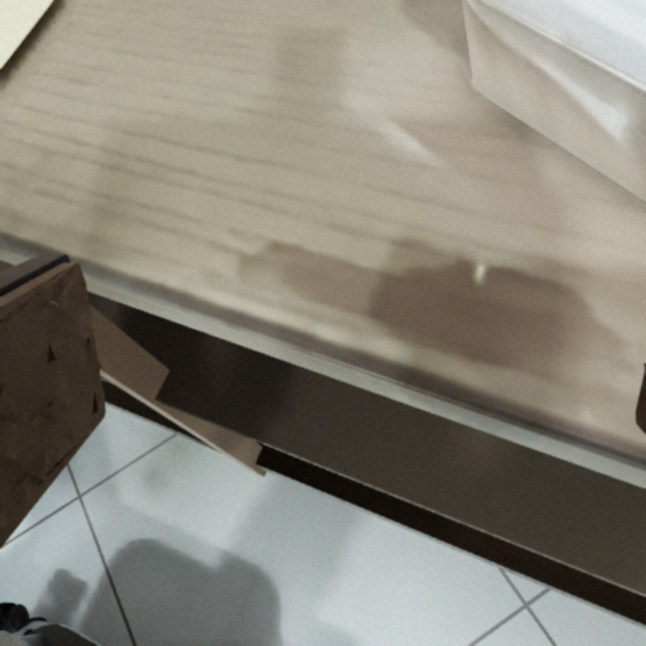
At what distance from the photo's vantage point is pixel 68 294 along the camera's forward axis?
0.074 meters

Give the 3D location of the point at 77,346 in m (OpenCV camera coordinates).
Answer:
(-0.034, 0.003, 0.077)

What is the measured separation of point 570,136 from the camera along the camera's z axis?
0.599 ft

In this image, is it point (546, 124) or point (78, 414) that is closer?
point (78, 414)

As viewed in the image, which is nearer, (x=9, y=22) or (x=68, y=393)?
(x=68, y=393)

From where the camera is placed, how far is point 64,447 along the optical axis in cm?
7.3

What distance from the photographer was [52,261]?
2.96 inches

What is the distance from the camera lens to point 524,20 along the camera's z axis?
15.1cm

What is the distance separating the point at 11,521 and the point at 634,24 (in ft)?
0.517

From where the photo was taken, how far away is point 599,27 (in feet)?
0.442

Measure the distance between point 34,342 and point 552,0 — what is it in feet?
0.474

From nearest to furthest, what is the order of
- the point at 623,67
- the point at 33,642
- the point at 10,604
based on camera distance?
the point at 623,67, the point at 33,642, the point at 10,604

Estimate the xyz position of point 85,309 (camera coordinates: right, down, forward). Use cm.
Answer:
(-3.4, -0.2, 7.9)

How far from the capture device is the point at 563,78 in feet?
0.541

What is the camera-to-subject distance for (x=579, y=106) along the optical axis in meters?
0.168

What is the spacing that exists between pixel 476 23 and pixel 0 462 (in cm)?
18.2

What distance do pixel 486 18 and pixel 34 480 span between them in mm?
176

